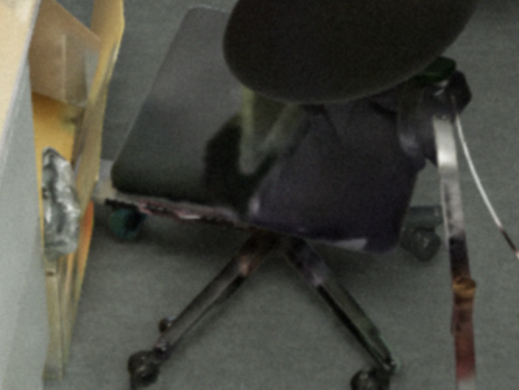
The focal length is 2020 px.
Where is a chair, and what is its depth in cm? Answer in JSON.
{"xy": [324, 39], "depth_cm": 298.6}
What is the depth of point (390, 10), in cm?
296.3
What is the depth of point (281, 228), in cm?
326.2
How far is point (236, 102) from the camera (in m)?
3.416
